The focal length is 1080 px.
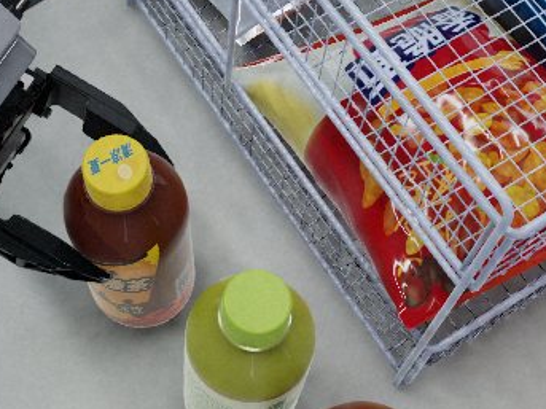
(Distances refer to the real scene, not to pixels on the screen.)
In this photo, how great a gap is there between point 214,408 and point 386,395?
133 millimetres

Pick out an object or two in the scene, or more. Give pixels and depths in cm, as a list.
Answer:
- green-capped drink bottle [223, 387]: 46.9 cm
- yellow-capped dark drink bottle [150, 269]: 50.5 cm
- white wire basket [371, 61]: 43.5 cm

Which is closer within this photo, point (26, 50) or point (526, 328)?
point (26, 50)

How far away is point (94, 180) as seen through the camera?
456 millimetres

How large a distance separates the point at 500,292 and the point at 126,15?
0.289m

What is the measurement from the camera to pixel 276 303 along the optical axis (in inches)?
17.44

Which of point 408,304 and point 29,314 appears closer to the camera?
point 408,304

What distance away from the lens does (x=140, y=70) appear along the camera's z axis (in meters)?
0.673

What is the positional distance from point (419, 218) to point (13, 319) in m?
0.253

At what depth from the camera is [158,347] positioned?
1.971ft

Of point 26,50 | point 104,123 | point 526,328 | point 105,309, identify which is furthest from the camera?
point 526,328

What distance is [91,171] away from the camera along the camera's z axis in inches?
18.01

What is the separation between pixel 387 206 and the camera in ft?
1.769

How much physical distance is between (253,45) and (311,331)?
263 millimetres

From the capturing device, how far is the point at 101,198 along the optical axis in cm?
46.0

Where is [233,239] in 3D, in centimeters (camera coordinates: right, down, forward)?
(-2.3, 2.0, 63.1)

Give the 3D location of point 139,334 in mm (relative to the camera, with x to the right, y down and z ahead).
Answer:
(-75, 73, 603)

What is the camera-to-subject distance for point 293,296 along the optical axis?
47.9 centimetres
